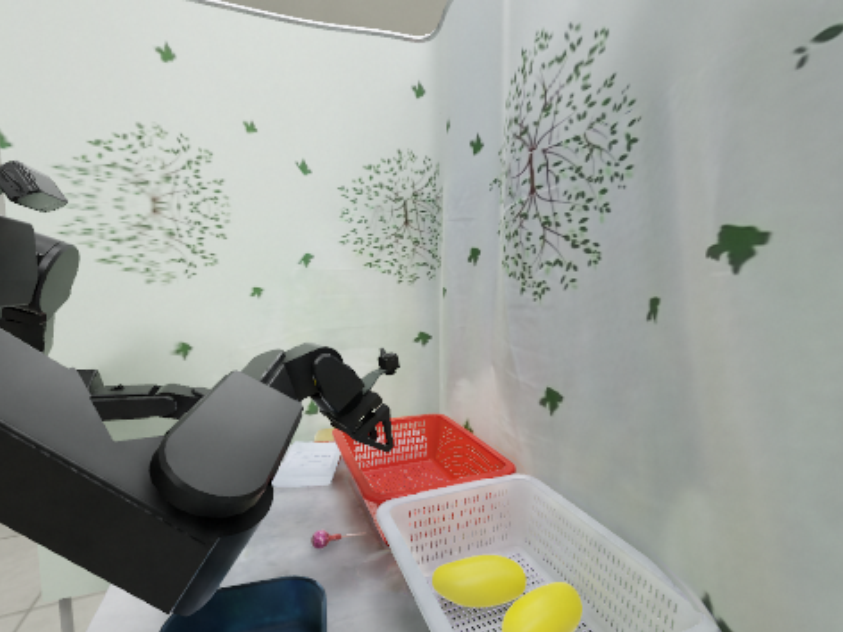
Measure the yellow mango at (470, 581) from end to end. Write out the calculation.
Actual size ≈ 12.0 cm
Edges: (432, 581), (526, 581)
Size in pixels = 526 − 432 = 94 px
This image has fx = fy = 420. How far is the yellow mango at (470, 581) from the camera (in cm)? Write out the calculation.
Depth = focal length × actual size / size in pixels = 420 × 12.0 / 94 = 53.6 cm
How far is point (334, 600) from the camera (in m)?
0.56
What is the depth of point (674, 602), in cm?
43.4
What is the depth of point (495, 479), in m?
0.68
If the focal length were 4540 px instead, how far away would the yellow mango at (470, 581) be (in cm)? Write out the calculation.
Depth = focal length × actual size / size in pixels = 4540 × 12.0 / 94 = 579.6 cm
